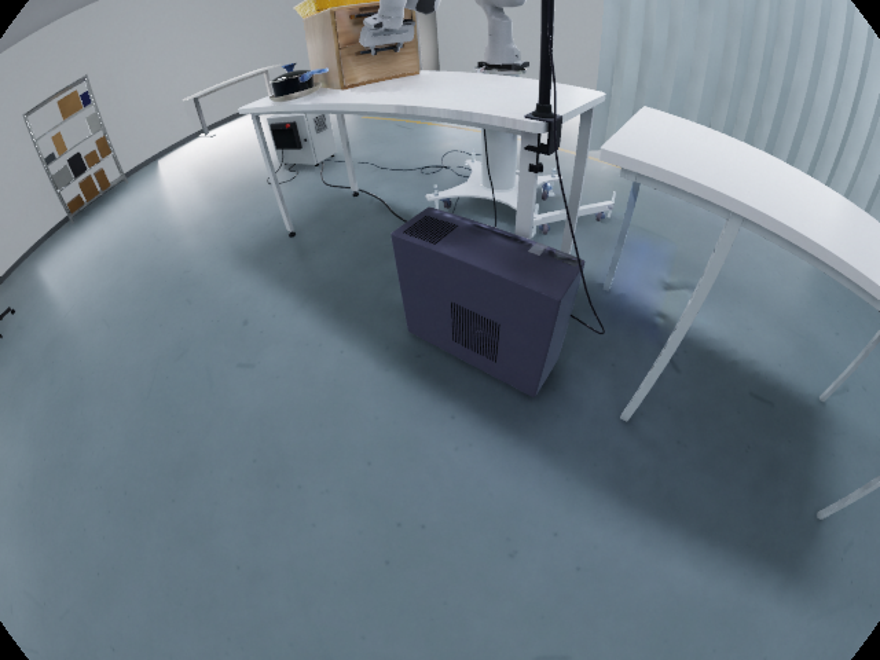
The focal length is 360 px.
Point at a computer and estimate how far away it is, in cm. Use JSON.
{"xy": [531, 301], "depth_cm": 82.0}
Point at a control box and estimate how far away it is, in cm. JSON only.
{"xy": [315, 143], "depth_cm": 235.5}
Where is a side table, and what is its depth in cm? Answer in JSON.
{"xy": [707, 171], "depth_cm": 51.4}
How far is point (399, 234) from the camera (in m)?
0.970
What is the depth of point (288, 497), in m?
0.899
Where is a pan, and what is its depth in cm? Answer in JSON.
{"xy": [300, 85], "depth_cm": 107.1}
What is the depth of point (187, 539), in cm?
78.3
